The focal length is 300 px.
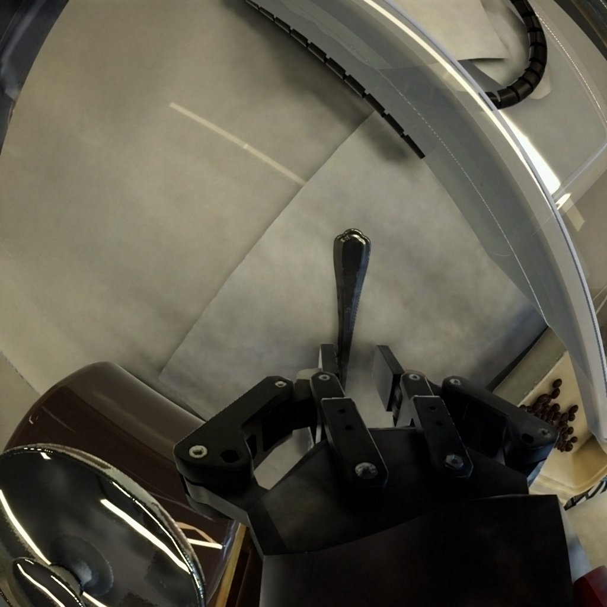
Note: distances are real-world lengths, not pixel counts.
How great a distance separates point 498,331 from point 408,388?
0.316ft

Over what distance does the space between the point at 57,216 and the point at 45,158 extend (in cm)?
5.1

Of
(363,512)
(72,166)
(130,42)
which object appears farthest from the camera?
(72,166)

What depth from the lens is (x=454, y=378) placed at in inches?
4.66

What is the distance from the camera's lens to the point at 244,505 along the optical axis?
65 mm

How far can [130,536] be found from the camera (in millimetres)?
76

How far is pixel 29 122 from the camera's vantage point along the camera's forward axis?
0.448 ft

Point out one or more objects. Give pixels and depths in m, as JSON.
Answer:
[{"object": "spiral plastic tube", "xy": [528, 88], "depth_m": 0.091}, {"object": "metal spoon", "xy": [348, 279], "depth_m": 0.158}]

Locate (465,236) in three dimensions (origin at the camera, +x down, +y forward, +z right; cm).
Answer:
(-3.7, 14.4, 8.9)

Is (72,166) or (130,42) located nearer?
(130,42)

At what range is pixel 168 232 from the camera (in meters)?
0.162

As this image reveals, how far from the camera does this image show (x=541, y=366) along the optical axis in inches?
5.39

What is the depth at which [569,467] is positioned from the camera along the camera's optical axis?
0.606 ft

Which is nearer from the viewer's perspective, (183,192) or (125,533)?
(125,533)

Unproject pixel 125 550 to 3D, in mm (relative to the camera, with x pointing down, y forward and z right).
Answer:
(97, 72, -70)

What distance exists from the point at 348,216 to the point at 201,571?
18.6cm

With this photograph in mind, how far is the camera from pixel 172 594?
0.070m
